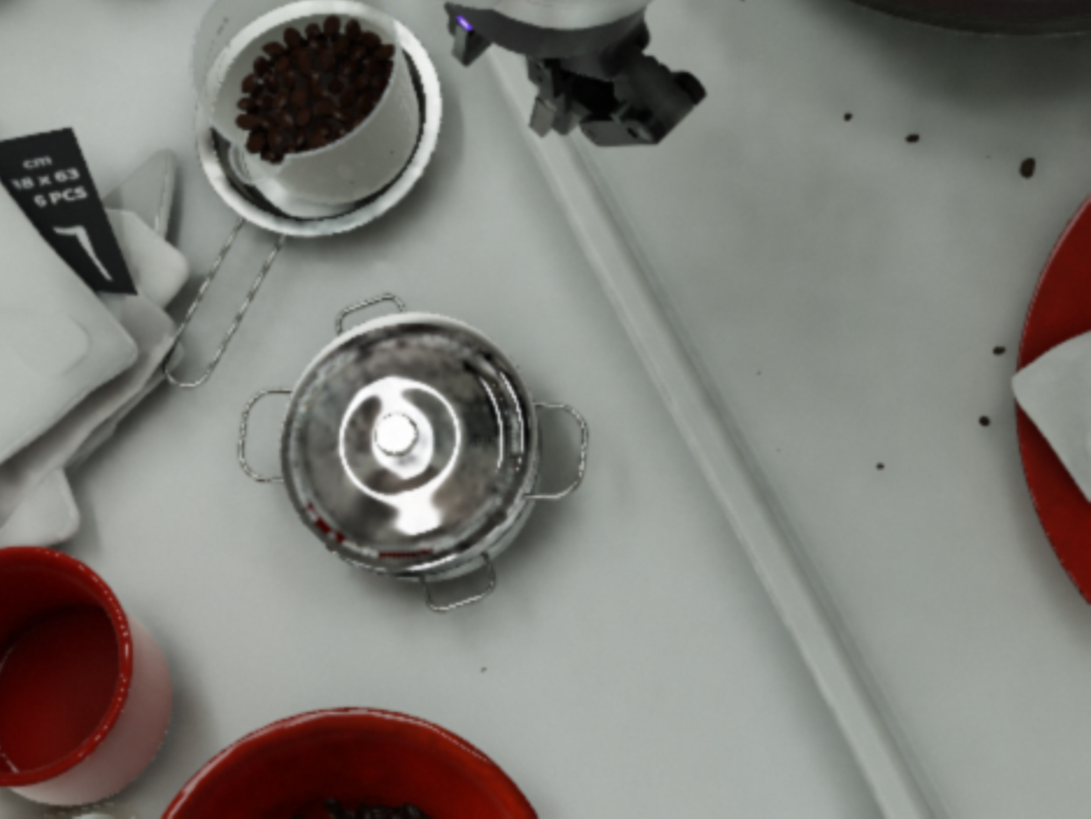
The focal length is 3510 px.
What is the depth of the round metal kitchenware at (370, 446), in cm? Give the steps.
Real size ~ 9.6 cm
Edge pixels: (281, 446), (530, 446)
Size in pixels = 530 - 281 = 249 px
Depth = focal length * real size / size in pixels = 3510 * 9.6 / 249 = 135.3 cm
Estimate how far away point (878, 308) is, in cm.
135.4
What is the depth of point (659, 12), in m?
1.41
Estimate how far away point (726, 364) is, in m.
1.36
